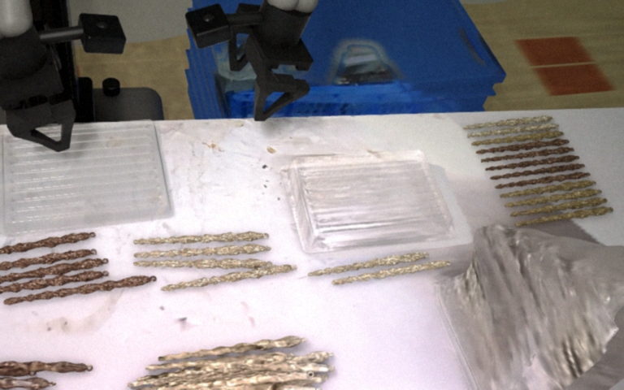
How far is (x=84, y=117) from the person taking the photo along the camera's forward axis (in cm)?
148.3

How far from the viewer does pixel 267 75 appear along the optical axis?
789 mm

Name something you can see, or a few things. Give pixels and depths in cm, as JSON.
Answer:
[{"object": "clear case lid", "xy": [375, 201], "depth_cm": 88.2}, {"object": "brown twisted stick", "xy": [557, 178], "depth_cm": 98.6}, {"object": "beige twisted stick", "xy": [153, 241], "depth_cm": 80.8}]

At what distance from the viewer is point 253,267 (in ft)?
2.664

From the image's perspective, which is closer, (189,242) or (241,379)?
(241,379)

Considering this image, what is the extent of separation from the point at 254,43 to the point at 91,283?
1.071 feet

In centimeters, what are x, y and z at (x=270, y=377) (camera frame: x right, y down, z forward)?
(-4.2, 18.5, 70.2)

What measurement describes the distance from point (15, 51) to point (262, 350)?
1.278 feet

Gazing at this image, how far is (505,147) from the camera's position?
1007 mm

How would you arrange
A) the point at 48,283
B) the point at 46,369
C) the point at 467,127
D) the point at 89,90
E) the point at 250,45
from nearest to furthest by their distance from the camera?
the point at 46,369 < the point at 48,283 < the point at 250,45 < the point at 467,127 < the point at 89,90

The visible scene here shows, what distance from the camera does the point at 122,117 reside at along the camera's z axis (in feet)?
5.275

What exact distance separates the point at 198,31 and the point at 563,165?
56.4 centimetres

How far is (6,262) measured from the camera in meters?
0.755

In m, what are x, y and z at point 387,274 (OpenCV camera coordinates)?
(0.091, 0.096, 0.836)

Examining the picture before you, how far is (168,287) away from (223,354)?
10.9 centimetres

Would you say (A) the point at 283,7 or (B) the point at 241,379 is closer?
(B) the point at 241,379

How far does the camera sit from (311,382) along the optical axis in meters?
0.732

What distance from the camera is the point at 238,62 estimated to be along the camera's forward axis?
2.967 ft
